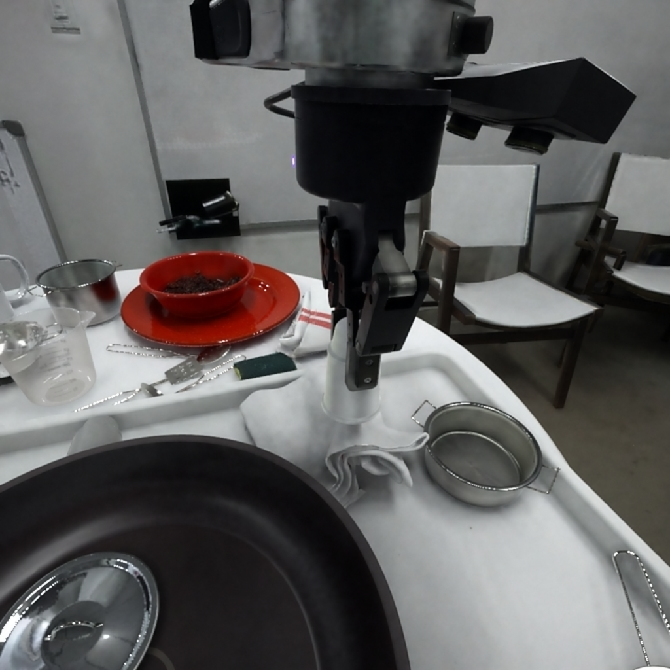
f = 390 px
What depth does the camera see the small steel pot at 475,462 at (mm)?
368 mm
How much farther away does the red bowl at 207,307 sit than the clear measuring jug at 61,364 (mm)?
154 mm
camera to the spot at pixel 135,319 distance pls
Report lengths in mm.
538 mm
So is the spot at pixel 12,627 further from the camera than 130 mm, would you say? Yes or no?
Yes
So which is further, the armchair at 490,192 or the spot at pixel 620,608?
The armchair at 490,192
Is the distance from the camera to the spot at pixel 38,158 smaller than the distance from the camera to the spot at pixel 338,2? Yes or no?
No
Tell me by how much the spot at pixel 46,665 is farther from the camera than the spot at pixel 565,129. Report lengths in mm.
55 mm
